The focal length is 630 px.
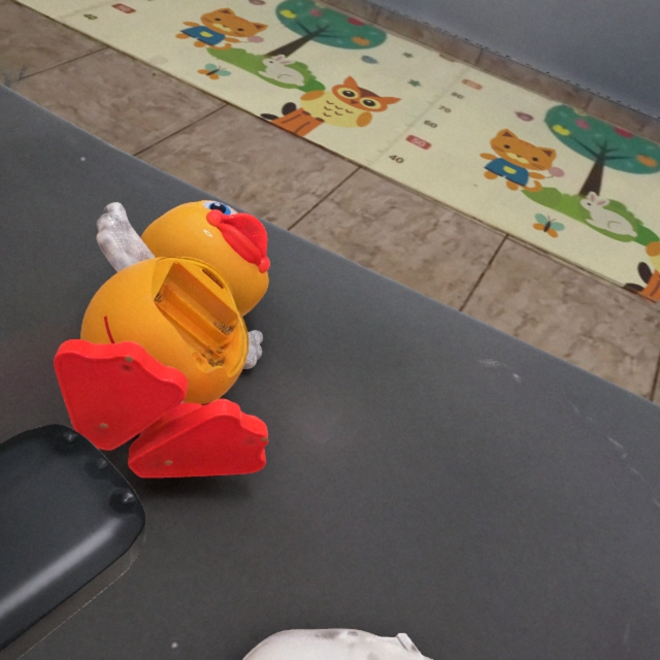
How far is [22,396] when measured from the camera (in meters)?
0.37

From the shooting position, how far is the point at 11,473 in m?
0.14

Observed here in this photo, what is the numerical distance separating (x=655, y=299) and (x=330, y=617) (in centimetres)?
121.1

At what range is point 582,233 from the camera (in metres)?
1.42

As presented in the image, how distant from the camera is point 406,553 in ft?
1.14

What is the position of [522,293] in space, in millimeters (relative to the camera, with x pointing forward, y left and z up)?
(1233, -376, 72)

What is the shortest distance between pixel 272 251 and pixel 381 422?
0.559 ft

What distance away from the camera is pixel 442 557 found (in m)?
0.35

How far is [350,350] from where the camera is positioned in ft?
1.45

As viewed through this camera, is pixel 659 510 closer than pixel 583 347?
Yes

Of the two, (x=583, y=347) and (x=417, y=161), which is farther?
(x=417, y=161)

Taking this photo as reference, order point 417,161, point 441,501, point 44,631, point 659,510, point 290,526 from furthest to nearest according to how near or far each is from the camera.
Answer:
point 417,161 → point 659,510 → point 441,501 → point 290,526 → point 44,631

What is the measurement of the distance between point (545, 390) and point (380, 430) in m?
0.13

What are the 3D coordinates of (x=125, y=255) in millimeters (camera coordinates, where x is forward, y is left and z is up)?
(345, 112, 41)

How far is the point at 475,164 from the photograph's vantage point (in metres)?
1.53

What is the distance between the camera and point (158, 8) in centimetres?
177.3

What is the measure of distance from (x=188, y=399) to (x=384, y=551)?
0.444ft

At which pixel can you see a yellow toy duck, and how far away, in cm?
(120, 372), 27.5 cm
